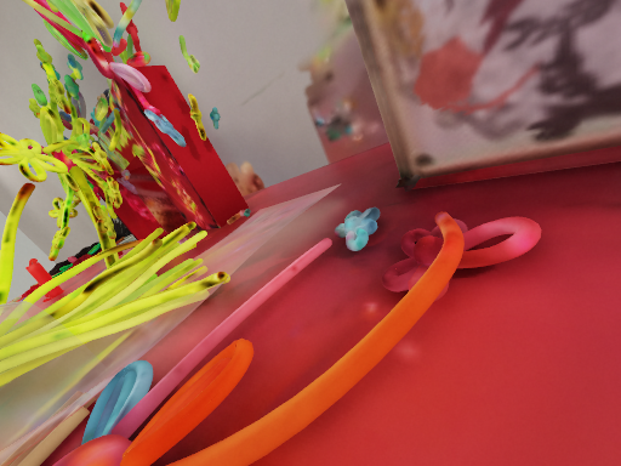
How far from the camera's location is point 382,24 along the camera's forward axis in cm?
12.4

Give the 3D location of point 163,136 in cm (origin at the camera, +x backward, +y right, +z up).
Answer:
(-28.6, -18.1, 11.8)

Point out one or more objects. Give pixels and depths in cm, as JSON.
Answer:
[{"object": "large yellow flower", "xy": [73, 174], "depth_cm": 33.8}, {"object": "wooden stick", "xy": [44, 448], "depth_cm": 9.1}]

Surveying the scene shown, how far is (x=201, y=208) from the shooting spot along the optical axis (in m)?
0.336

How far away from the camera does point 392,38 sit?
0.124 metres

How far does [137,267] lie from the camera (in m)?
0.179

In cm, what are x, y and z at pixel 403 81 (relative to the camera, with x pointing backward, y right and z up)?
(-13.2, 5.2, 8.5)

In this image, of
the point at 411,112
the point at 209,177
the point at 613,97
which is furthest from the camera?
the point at 209,177

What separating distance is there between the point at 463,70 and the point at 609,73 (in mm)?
49

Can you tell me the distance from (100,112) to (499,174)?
0.465 meters

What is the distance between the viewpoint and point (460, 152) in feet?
0.433

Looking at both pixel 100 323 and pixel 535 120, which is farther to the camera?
pixel 100 323

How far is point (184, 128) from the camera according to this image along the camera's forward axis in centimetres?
30.9

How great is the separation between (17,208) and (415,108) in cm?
30.3

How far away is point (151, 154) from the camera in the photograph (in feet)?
1.100

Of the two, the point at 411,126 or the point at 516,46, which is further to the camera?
the point at 411,126

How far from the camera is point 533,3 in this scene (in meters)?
0.090

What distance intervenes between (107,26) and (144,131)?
0.465ft
